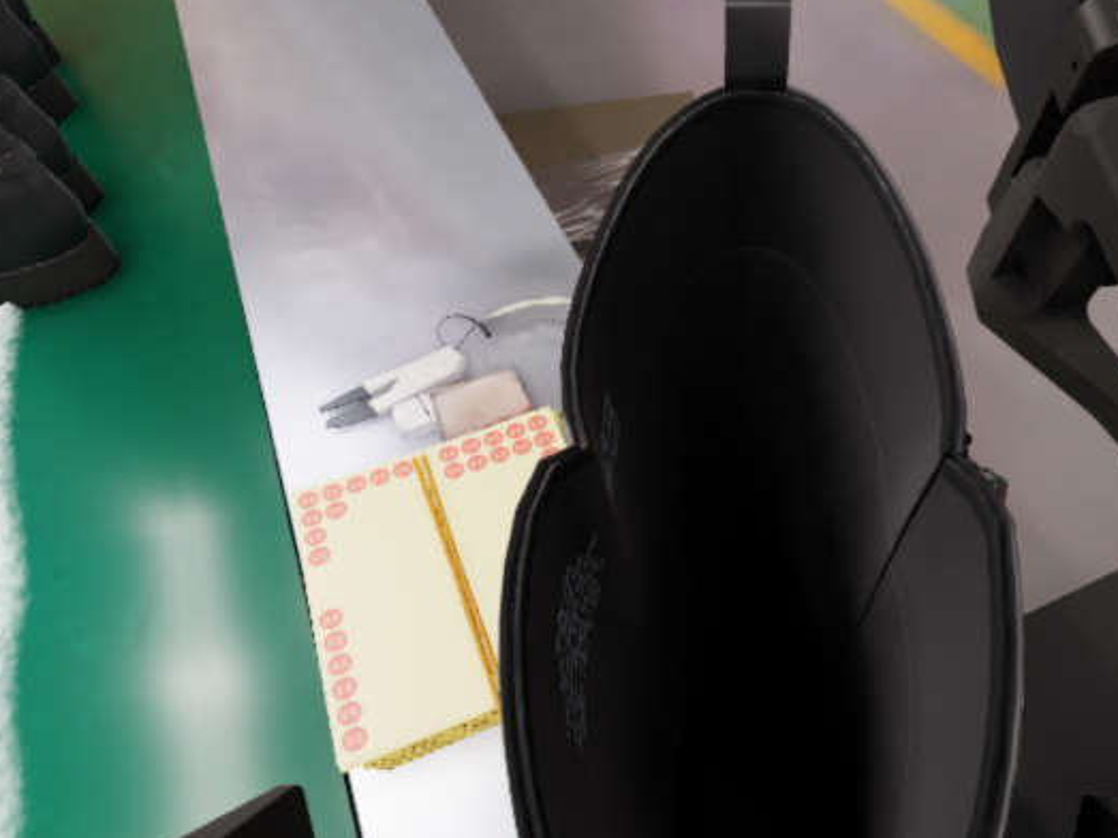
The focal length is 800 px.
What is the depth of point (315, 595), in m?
0.428
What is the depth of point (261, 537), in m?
0.512
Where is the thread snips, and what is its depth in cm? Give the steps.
Location: (445, 368)
Edge pixels: (324, 425), (463, 356)
Apparent size = sqrt((463 - 324)^2 + (425 - 356)^2) = 155 px
Physical size: about 10.1 cm
Depth = focal length * physical size / apparent size = 800 * 10.1 / 155 = 52.1 cm
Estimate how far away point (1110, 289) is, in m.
1.590
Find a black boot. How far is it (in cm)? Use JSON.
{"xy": [845, 689], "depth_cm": 17.3}
